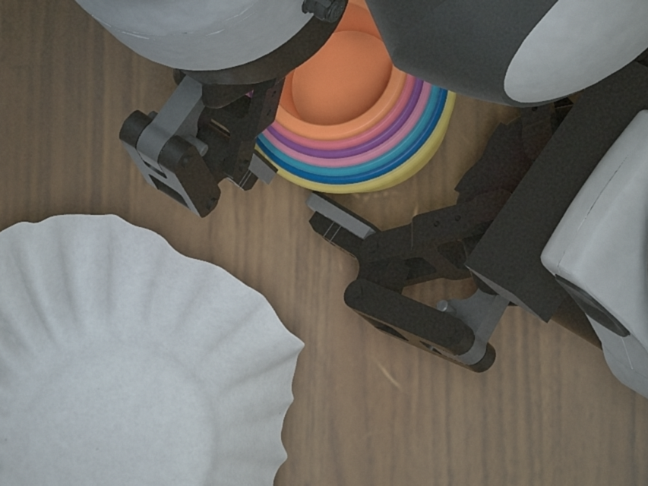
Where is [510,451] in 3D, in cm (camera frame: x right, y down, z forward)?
(7.2, 8.1, 115.9)

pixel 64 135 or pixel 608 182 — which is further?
pixel 64 135

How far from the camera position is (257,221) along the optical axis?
1197 mm

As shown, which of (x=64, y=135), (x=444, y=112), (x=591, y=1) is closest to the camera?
(x=591, y=1)

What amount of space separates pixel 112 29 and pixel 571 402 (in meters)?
0.310

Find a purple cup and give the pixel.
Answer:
[409,110]

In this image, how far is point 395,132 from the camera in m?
1.128

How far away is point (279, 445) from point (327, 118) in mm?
128

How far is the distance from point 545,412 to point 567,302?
105 millimetres

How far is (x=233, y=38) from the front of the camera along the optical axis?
36.38 inches

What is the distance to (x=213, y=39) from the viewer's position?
0.920 meters

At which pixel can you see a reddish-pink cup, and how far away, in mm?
(365, 137), 1123 mm

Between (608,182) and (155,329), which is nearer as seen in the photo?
(608,182)

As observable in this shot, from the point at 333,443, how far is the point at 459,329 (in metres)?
0.103

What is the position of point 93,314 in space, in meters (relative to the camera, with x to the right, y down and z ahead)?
(-0.091, 0.029, 1.190)

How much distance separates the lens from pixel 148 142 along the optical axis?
101.6cm

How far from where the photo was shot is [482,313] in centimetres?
110.1

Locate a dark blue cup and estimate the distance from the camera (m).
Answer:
[421,137], 1.138 m

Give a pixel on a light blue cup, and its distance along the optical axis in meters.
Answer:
(320, 171), 1.138 meters

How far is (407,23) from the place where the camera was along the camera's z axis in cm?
81.0

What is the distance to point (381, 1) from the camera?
2.690 ft
